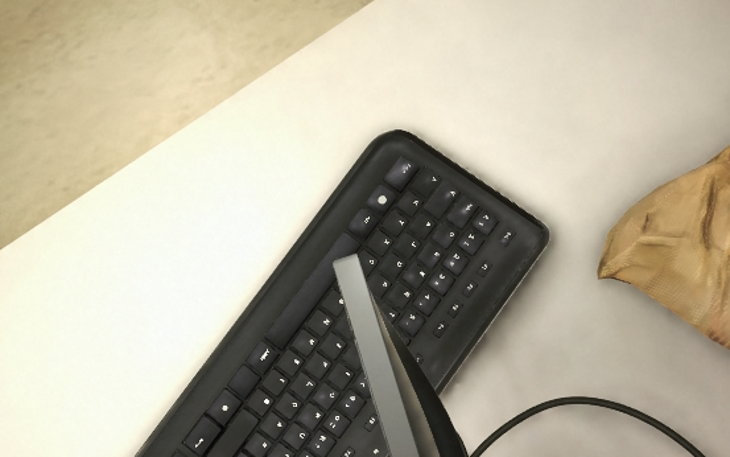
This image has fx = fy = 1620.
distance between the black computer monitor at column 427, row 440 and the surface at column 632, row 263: 0.50 metres
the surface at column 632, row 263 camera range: 1.22 metres
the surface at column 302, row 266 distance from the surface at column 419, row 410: 0.49 metres
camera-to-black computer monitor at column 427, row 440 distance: 0.76 metres
